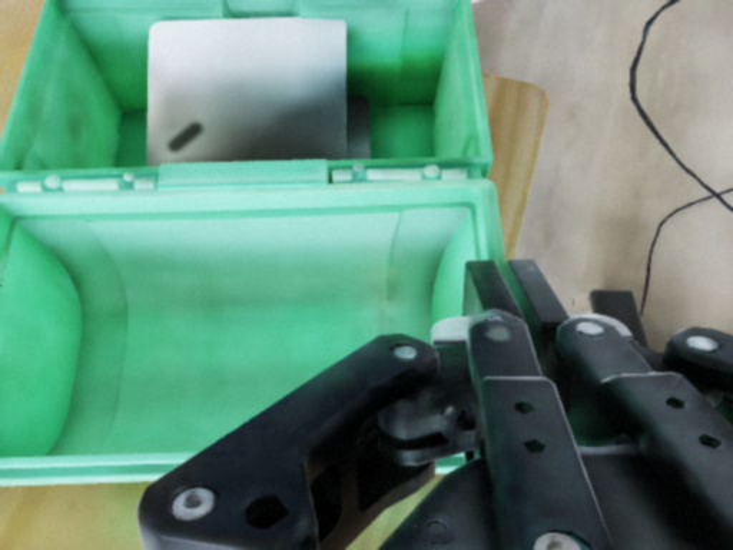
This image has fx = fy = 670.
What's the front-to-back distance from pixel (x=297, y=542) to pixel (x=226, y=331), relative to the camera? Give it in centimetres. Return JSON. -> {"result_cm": 12.5}
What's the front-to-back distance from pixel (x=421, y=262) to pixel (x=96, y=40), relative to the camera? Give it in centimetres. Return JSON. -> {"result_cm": 3.2}
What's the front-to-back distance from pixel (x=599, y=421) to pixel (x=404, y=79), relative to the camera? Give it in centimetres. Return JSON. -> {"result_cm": 14.8}
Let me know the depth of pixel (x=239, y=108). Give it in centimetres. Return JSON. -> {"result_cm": 22.6}
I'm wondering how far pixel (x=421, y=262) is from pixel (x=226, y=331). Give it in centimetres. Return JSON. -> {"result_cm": 6.3}
